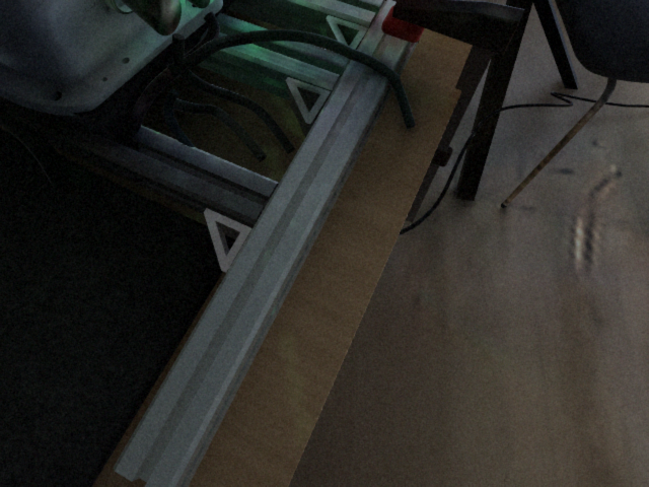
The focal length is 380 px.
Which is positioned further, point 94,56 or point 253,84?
point 253,84

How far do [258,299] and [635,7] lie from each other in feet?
3.114

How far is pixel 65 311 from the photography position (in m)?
0.275

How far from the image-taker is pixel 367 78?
1.060 ft

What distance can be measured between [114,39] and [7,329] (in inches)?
8.90

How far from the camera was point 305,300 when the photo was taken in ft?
0.943

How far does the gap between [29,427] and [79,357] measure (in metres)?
0.049

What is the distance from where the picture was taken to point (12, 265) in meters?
0.288

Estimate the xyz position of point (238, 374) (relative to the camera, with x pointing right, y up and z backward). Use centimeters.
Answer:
(-5.5, -8.5, -24.7)

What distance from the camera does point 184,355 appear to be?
23.8 cm

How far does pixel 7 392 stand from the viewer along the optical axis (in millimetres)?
256

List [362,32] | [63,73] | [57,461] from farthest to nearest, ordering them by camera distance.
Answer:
[362,32] → [63,73] → [57,461]

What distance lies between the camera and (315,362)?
10.70 inches

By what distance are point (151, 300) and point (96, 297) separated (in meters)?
0.041

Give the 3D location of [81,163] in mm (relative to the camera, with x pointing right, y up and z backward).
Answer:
(-212, 69, -333)

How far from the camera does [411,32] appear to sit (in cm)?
31.5

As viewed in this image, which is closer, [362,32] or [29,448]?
[29,448]
